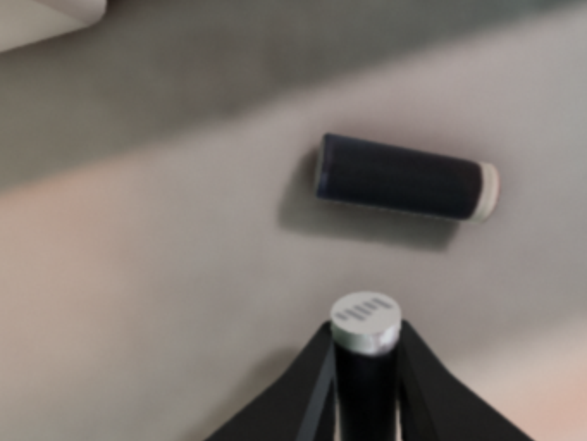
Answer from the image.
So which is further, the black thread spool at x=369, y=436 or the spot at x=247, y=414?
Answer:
black thread spool at x=369, y=436
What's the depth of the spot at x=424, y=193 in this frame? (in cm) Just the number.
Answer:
11.3
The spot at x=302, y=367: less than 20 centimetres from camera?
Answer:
Yes
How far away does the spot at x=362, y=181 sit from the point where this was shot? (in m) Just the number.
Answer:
0.112
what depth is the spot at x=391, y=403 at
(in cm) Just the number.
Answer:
10.7
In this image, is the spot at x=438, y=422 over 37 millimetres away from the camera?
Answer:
Yes
